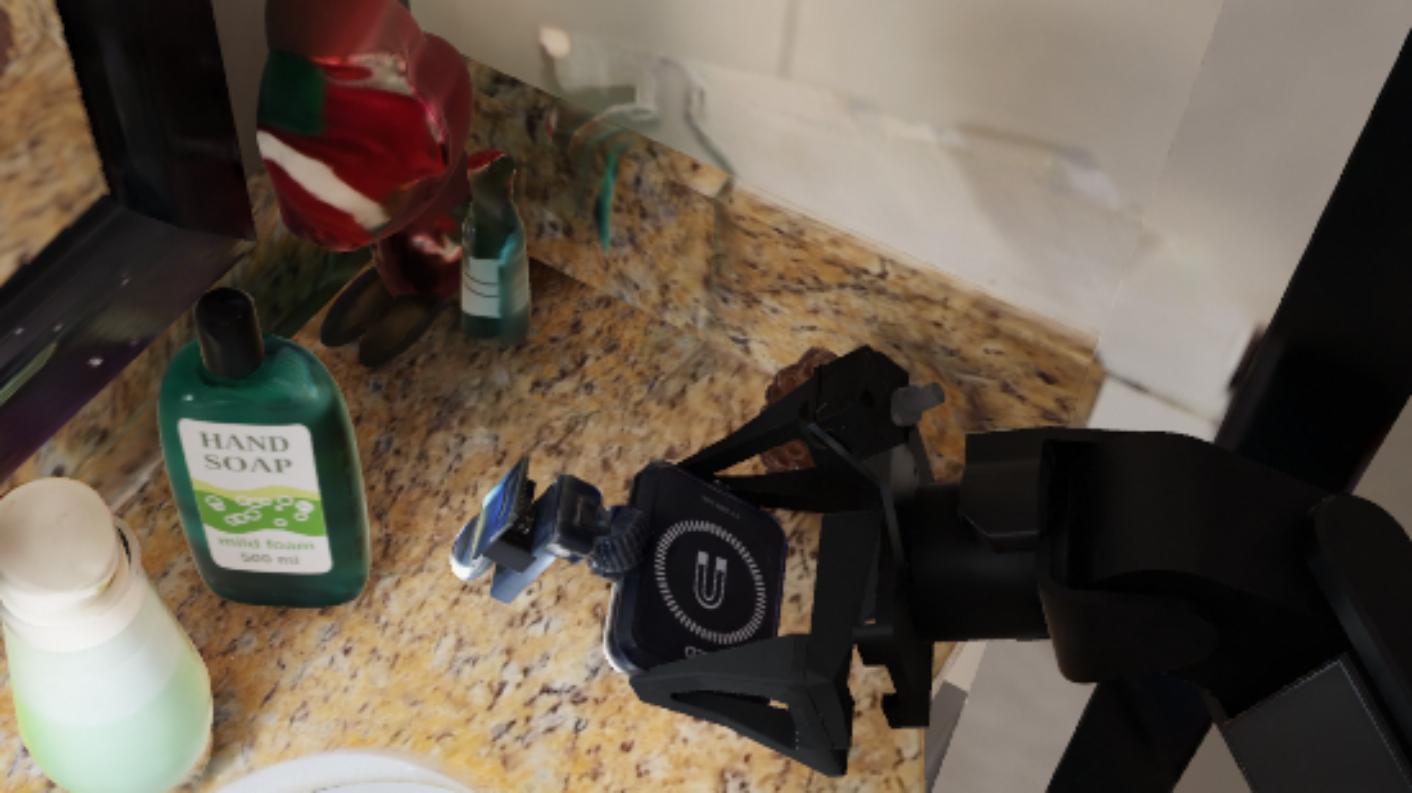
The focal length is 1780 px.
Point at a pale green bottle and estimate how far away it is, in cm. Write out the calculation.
Position in the image: (116, 771)
Endpoints: (25, 748), (209, 678)
Size in pixels = √((209 − 25)² + (748 − 678)²) = 197 px
Real size ≈ 7.6 cm
Distance = focal length × real size / size in pixels = 1780 × 7.6 / 197 = 68.7 cm
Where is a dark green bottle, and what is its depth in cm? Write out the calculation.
Position in the image: (281, 427)
Endpoints: (172, 488), (359, 457)
Size in pixels = √((359 − 172)² + (488 − 457)²) = 190 px
Real size ≈ 8.0 cm
Distance = focal length × real size / size in pixels = 1780 × 8.0 / 190 = 74.9 cm
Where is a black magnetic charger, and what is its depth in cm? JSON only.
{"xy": [686, 576], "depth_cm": 65.9}
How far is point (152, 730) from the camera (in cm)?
69.4
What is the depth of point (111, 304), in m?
0.729
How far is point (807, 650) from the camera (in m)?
0.589
